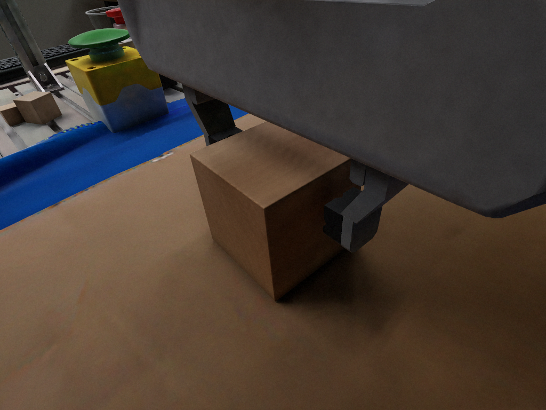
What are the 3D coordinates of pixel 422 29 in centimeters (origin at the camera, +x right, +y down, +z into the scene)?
(2.8, -3.3, 6.0)

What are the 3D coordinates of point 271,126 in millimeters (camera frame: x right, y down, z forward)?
(-1, -42, 171)

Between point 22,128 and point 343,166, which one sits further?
point 22,128

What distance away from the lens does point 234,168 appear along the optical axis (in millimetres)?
141

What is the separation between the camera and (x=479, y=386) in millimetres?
118

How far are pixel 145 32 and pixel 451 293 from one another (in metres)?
0.196

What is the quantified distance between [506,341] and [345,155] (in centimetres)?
10.9

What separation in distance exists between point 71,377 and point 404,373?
0.137m

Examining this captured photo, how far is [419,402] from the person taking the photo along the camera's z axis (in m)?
0.116

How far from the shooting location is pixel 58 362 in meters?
0.140

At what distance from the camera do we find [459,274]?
0.519ft

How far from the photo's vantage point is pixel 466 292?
0.150 m

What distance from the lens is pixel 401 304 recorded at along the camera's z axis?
5.84 inches

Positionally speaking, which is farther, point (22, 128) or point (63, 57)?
point (63, 57)

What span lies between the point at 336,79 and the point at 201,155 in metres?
0.087

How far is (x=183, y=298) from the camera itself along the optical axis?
16.1cm

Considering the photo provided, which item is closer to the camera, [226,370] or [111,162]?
[226,370]

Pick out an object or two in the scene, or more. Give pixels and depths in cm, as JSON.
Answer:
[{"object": "green button box", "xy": [124, 77], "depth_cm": 32.6}, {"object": "smallest wooden cube", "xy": [15, 116], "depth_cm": 38.2}]
